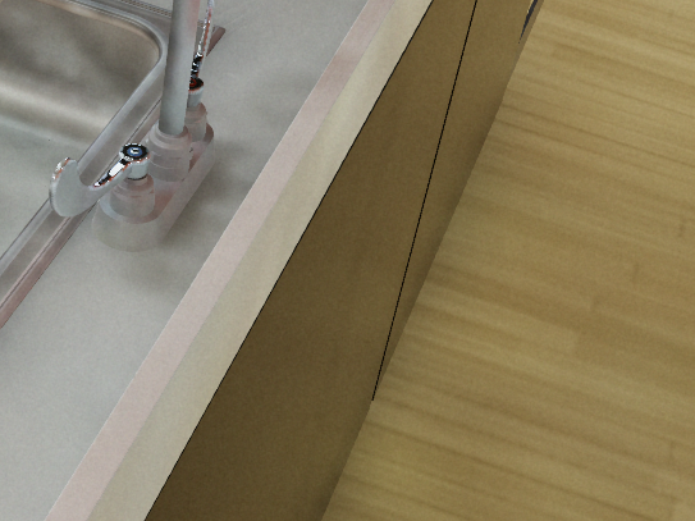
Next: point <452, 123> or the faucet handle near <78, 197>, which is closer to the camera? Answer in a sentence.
The nearer one is the faucet handle near <78, 197>.

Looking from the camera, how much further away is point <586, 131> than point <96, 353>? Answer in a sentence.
That's about 192 centimeters.

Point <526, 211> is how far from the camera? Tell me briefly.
Close to 273 centimeters.

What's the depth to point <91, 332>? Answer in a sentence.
That's 106 centimeters.

